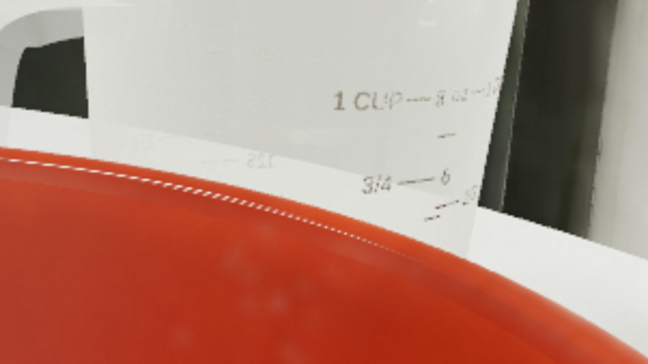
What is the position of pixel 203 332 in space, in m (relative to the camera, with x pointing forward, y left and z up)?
(0.139, 0.013, -0.016)

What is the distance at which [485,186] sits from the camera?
27.02 inches

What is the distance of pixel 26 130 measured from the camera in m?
0.446

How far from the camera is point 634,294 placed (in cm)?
32.5

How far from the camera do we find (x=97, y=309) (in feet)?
0.475

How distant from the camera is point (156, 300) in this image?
142mm

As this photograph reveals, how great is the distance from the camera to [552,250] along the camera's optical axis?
1.164 ft

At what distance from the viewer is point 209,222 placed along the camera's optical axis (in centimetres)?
14.0

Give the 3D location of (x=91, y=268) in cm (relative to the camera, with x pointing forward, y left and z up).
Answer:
(14.5, 2.6, -1.0)

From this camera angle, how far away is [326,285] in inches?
5.18

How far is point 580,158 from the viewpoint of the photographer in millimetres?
790
